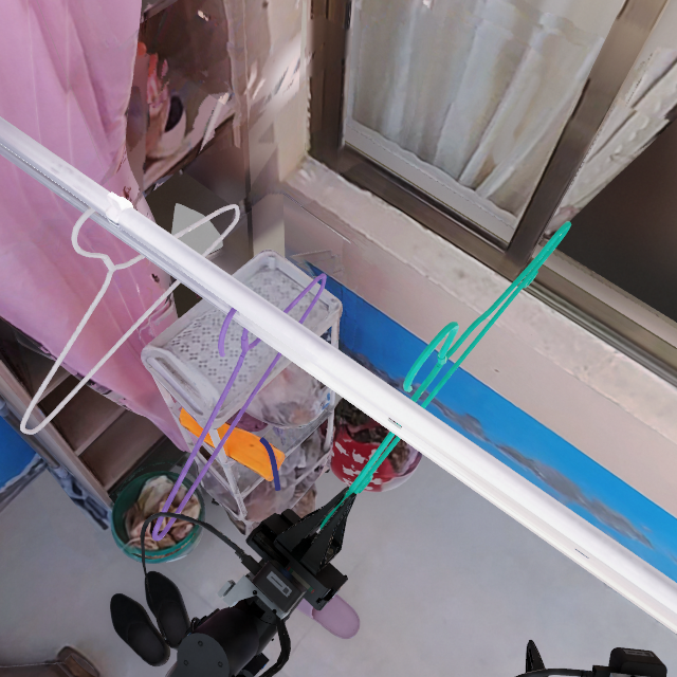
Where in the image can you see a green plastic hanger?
[442, 360]

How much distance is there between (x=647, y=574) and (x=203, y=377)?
2.830 ft

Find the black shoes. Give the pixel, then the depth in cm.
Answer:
(136, 638), 188.3 cm

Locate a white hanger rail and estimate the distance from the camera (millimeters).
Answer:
(178, 257), 613 millimeters

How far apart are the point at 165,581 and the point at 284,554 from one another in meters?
1.443

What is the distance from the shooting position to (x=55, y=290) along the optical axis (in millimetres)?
1062

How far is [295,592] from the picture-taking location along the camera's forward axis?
1.930 ft

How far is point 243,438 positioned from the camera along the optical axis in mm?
1387

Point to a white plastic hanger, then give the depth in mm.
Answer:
(84, 381), 864 mm

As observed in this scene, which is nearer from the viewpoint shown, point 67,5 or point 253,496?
point 67,5

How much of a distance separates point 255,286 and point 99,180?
0.381 meters

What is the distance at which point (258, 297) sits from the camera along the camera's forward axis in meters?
0.598

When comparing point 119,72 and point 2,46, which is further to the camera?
point 119,72

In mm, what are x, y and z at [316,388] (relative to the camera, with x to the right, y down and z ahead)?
(-43, 100, 1329)

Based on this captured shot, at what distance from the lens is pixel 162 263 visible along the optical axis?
0.672 metres

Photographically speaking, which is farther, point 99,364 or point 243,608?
point 99,364

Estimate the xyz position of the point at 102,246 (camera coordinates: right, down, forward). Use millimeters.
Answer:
(-385, -149, 1087)

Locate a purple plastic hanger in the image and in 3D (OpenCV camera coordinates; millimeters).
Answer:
(205,431), at (-146, 102, 734)

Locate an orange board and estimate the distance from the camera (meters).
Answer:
(257,455), 1.376 meters

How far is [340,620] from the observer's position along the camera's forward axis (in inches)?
75.87

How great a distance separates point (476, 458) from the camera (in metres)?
0.539

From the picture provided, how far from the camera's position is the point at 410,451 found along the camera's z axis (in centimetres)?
202.8

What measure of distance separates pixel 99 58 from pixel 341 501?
62.1cm
